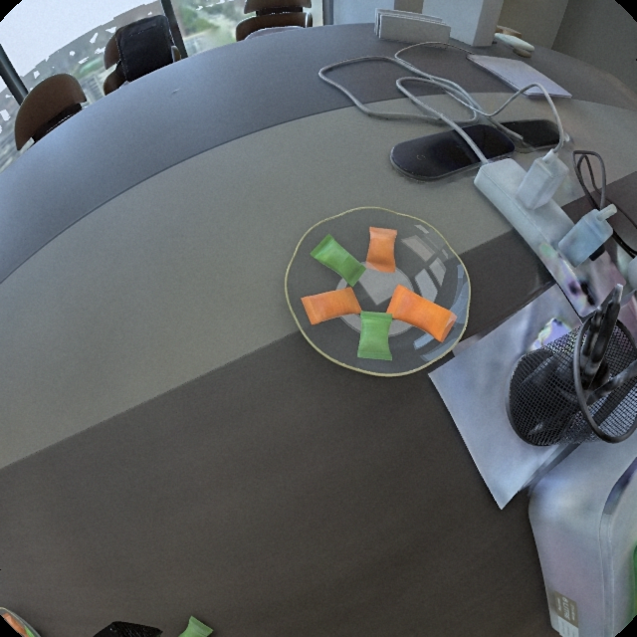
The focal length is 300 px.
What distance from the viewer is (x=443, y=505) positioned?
192 mm

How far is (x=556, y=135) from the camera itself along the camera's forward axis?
14.75 inches

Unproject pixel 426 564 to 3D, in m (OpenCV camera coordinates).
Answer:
(0.087, 0.198, 0.173)

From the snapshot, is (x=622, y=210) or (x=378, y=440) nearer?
(x=378, y=440)

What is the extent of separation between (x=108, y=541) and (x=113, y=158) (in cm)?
53.7

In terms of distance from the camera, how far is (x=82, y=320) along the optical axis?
0.261 meters

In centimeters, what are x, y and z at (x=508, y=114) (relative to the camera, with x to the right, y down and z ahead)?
(35.8, -38.4, 39.4)

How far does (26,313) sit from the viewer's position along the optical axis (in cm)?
27.0

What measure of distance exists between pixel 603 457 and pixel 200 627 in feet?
1.197

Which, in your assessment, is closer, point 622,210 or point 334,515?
point 334,515

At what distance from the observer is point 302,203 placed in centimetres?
30.2

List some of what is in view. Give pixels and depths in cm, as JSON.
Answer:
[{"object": "white power strip", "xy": [540, 223], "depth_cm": 25.4}, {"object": "cables", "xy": [464, 96], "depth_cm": 38.0}, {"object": "clear glass dish", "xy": [337, 340], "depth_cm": 23.2}, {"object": "black mesh pen holder", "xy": [512, 387], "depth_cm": 21.9}]

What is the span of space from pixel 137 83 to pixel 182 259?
0.696 metres

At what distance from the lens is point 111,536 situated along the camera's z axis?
0.588 ft

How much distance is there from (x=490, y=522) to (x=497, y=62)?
98.8 centimetres

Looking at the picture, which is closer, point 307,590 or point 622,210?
point 307,590

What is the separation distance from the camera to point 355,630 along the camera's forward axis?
15.0 cm

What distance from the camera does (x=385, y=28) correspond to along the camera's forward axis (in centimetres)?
51.5
